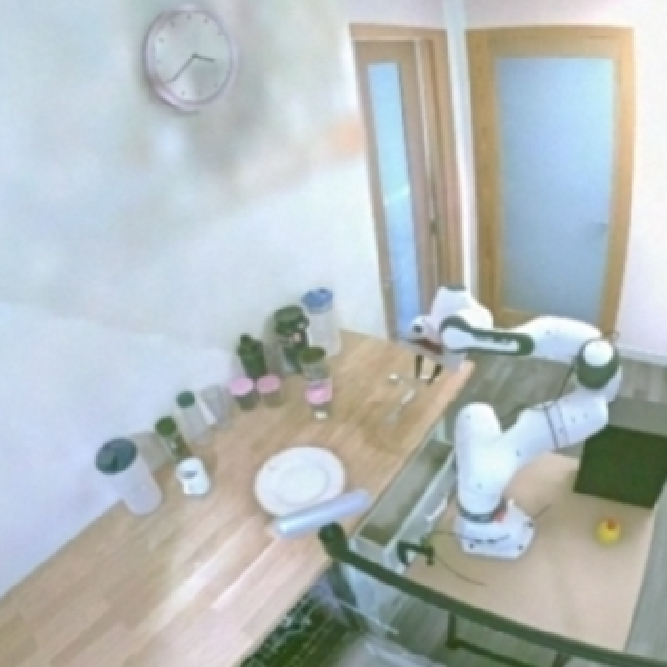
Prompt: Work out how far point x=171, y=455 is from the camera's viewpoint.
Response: Maybe 133 cm.

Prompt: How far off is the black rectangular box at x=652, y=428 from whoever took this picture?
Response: It's 91 cm away.

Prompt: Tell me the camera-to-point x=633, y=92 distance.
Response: It's 176 cm away.

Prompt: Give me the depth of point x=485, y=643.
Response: Around 144 cm.

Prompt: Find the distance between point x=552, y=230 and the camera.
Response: 253 cm or so.

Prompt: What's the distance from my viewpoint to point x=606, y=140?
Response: 203 cm or so.

